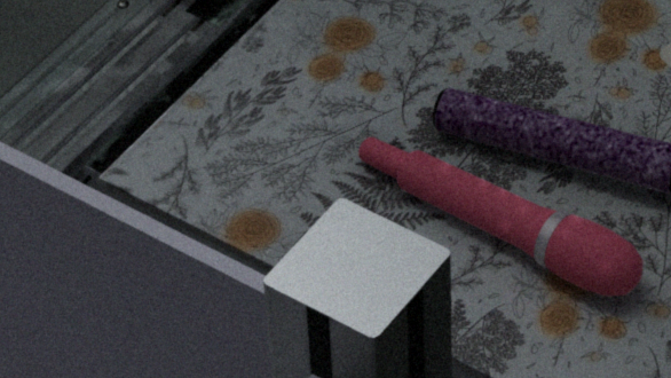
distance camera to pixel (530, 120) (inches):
84.0
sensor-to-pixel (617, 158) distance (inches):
82.9
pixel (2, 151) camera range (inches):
35.5
